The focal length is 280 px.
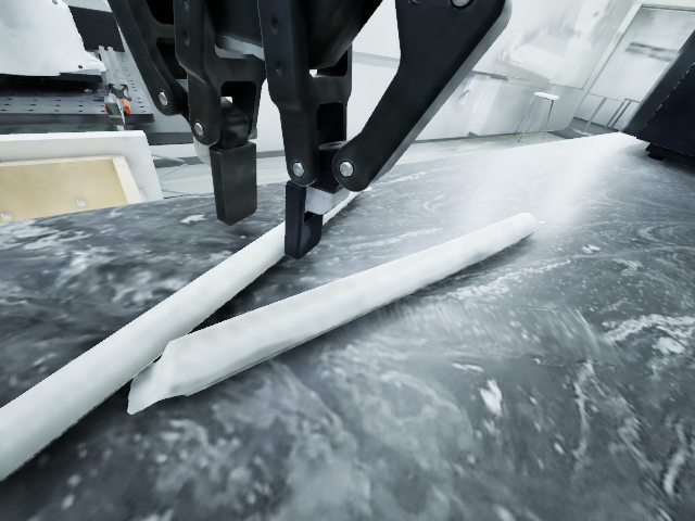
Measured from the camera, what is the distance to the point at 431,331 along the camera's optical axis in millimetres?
119

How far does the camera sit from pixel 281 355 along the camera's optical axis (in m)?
0.10

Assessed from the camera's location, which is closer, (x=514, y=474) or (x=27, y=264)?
(x=514, y=474)

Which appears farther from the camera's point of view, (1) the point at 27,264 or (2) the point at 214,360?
(1) the point at 27,264

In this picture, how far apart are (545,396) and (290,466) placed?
95mm

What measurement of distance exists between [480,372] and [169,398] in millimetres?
107

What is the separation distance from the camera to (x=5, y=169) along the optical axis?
0.29 meters

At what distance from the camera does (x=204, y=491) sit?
0.225 ft

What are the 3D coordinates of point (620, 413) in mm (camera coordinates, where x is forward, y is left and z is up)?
(105, -103, -57)

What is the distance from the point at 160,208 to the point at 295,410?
0.13 meters

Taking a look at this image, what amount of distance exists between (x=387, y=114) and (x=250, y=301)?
8.6 cm

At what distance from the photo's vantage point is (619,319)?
0.15m

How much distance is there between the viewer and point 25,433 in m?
0.06

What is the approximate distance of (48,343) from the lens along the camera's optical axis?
8.9cm

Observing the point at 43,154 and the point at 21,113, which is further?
the point at 21,113

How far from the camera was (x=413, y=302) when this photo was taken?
0.13m

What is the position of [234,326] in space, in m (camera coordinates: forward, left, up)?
(0.086, 0.035, -0.020)
